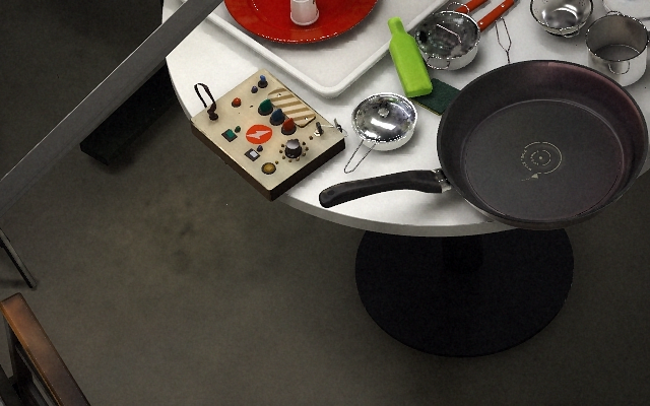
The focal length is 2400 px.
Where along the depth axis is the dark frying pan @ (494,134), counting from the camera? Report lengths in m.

3.63 m

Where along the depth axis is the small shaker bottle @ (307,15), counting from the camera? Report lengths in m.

3.78 m

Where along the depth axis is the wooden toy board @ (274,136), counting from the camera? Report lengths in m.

3.63 m

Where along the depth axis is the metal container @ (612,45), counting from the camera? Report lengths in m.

3.73 m

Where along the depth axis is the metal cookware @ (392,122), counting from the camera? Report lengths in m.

3.63 m

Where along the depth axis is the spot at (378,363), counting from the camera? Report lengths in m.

4.27 m

